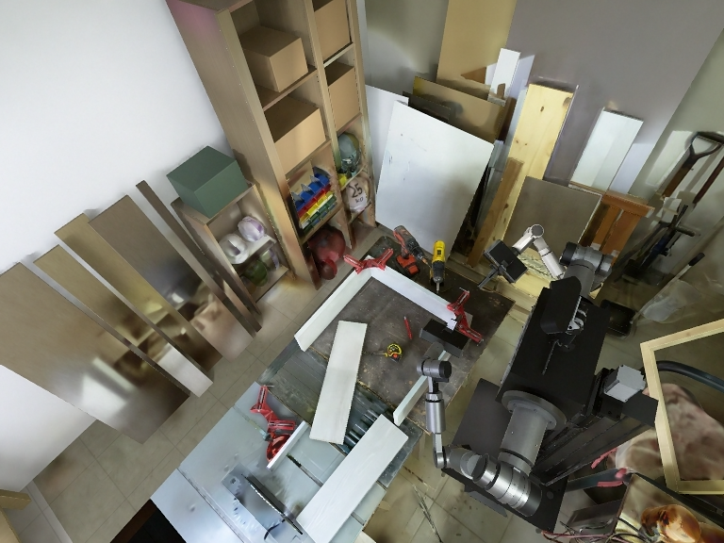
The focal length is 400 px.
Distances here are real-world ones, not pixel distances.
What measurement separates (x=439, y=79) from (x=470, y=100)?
1.076ft

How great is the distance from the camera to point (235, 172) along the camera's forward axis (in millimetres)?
2072

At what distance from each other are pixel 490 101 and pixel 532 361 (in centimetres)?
180.4

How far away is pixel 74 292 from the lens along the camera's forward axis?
1827 mm

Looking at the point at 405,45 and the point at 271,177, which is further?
the point at 405,45

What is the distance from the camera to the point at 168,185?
2.159 meters

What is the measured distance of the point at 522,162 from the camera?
2.316 m

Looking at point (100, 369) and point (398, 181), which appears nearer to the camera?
point (100, 369)

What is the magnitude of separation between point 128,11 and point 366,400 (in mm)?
1852

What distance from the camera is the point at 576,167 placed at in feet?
7.404

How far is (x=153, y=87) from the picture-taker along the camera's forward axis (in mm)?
1869

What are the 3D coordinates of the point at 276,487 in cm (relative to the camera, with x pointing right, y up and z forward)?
(-29.0, -73.7, 135.9)

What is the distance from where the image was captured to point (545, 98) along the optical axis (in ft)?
6.770

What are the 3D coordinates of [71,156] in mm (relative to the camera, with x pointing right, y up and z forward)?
(-1262, 497, 1732)

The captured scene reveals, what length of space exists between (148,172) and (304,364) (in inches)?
51.25

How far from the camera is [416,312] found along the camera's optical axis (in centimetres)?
169.3

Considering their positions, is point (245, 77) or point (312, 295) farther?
point (312, 295)
